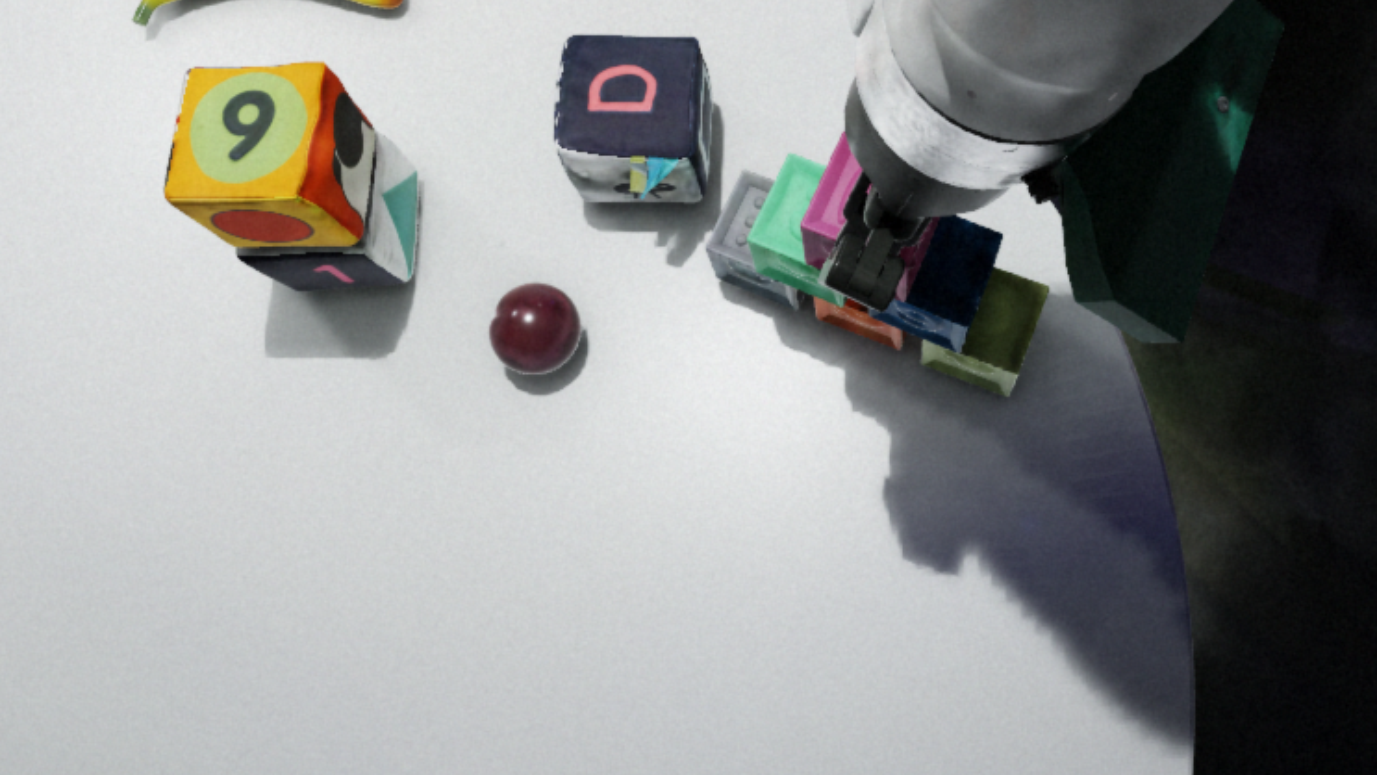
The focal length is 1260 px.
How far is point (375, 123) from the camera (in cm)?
82.9
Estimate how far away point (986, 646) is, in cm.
67.9
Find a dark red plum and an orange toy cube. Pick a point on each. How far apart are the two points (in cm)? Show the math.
Dark red plum: pixel (549, 334), depth ≈ 72.2 cm
Orange toy cube: pixel (256, 127), depth ≈ 65.3 cm
Offset in the image plane ≈ 18.0 cm
Depth offset = 72.2 − 65.3 = 6.9 cm
Straight-line distance = √(offset in the image plane² + depth offset²) = √(18.0² + 6.9²) = 19.3 cm
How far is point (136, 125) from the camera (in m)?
0.845
